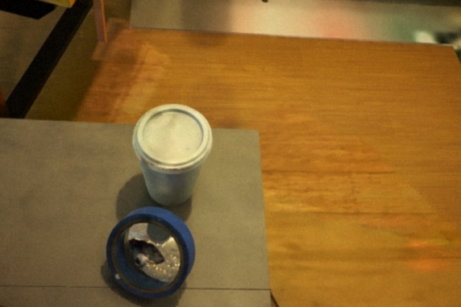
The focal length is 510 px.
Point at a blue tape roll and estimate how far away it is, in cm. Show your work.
Location: (163, 215)
Opposite edges: (125, 289), (175, 215)
Span in the image = √((175 − 125)² + (289 − 215)²) = 89 px
Real span ≈ 9.8 cm
Depth = focal length × real span ÷ span in the image = 510 × 9.8 ÷ 89 = 56.2 cm
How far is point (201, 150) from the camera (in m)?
0.54
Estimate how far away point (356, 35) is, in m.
1.91
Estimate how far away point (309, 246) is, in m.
1.44
